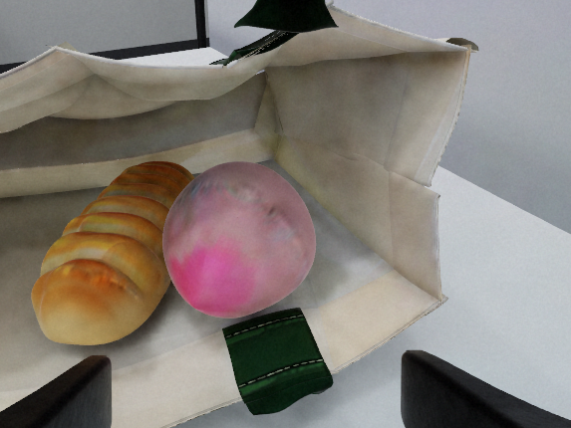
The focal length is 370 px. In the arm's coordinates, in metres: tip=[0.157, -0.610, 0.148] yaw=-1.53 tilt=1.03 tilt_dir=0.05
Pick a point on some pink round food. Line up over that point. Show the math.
Pink round food: pixel (239, 216)
Where the gripper would land: below the picture
Error right in the picture ≈ -0.004 m
Error up in the picture ≈ 0.064 m
Picture right, in the arm's axes = (cos(yaw), sin(yaw)) = (cos(-1.53), sin(-1.53)) = (0.041, -0.999)
Picture up, in the arm's axes = (-sin(yaw), cos(yaw)) = (0.999, 0.041)
Move = error right × picture right + error up × picture up = -0.004 × (0.041, -0.999) + 0.064 × (0.999, 0.041) = (0.064, 0.007) m
Target = tip + move = (0.157, -0.610) + (0.064, 0.007) = (0.221, -0.603) m
Distance to move = √(0.064² + 0.007²) = 0.064 m
Lined up to begin with (within 0.02 m)? 0.064 ≥ 0.02, so no
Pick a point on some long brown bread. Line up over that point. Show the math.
Long brown bread: pixel (130, 215)
Where the gripper would land: below the picture
Error right in the picture ≈ -0.065 m
Error up in the picture ≈ 0.104 m
Picture right, in the arm's axes = (cos(yaw), sin(yaw)) = (cos(-1.53), sin(-1.53)) = (0.041, -0.999)
Picture up, in the arm's axes = (-sin(yaw), cos(yaw)) = (0.999, 0.041)
Move = error right × picture right + error up × picture up = -0.065 × (0.041, -0.999) + 0.104 × (0.999, 0.041) = (0.101, 0.069) m
Target = tip + move = (0.157, -0.610) + (0.101, 0.069) = (0.258, -0.541) m
Distance to move = √(0.101² + 0.069²) = 0.122 m
Lined up to begin with (within 0.02 m)? 0.122 ≥ 0.02, so no
